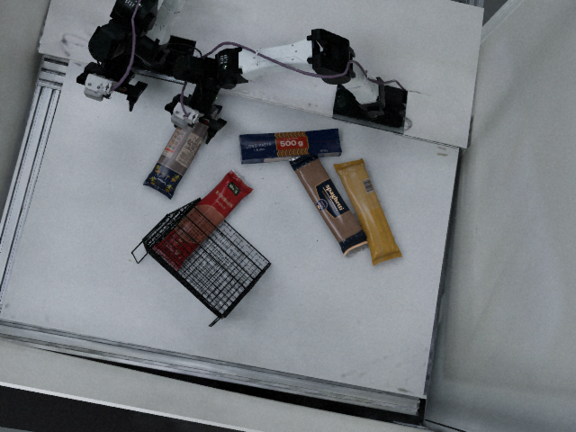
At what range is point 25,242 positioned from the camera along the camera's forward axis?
68.29 inches

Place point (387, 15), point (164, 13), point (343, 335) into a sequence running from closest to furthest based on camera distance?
1. point (164, 13)
2. point (343, 335)
3. point (387, 15)

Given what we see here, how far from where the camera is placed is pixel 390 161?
6.306 ft

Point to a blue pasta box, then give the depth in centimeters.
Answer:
(253,147), 183.0 centimeters

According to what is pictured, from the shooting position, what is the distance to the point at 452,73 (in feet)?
6.54

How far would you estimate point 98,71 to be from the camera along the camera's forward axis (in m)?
1.54

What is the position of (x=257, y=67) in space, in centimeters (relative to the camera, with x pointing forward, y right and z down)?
(156.4, -6.9, -33.7)

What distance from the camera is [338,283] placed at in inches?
72.36

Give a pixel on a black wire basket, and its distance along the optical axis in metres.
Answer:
[166, 265], 1.582 metres

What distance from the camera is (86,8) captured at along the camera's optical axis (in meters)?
1.86

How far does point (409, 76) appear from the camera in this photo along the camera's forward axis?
1.97 meters

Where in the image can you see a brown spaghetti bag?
[345, 234]

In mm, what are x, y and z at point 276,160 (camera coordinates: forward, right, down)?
(1863, -30, -150)

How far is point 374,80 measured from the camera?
171.4 cm

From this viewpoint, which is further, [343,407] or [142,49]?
[343,407]

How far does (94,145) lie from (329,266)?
700 millimetres

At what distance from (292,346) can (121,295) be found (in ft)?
1.50

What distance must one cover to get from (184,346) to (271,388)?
25.1 centimetres

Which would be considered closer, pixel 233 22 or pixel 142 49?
pixel 142 49

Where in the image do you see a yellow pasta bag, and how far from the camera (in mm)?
[378,227], 1846 mm

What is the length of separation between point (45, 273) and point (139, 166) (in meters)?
0.36
